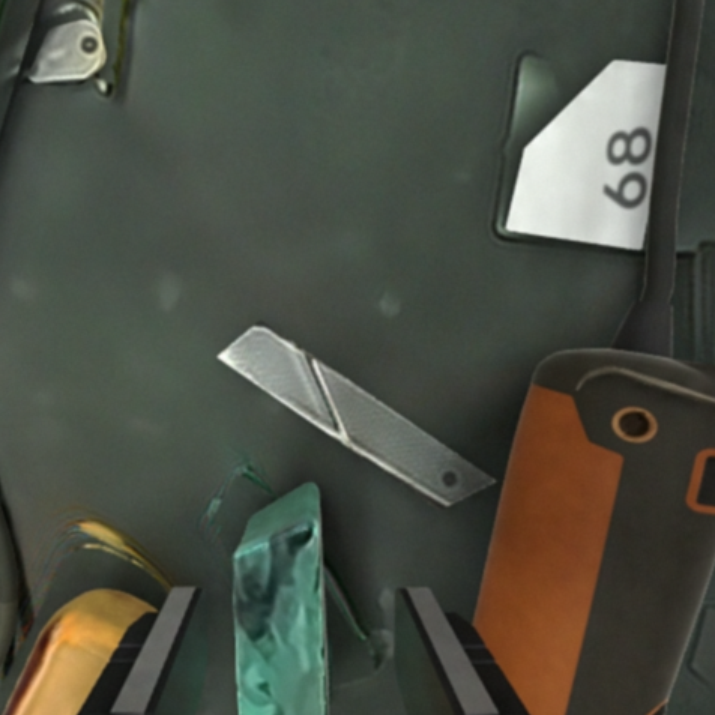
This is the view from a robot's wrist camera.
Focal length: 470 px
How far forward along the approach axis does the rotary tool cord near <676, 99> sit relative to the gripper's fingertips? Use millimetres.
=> 18 millimetres
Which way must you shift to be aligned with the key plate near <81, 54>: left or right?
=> left
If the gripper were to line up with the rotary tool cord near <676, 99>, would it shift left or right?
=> right
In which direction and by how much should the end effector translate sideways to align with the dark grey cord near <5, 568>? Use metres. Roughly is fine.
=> left: 0.10 metres
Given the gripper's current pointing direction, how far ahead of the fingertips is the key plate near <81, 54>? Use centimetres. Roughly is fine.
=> 5 centimetres
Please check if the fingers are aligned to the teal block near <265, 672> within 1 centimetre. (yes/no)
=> no
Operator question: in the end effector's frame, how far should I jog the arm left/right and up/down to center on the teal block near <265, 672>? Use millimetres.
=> left: 9 millimetres, then down: 23 millimetres
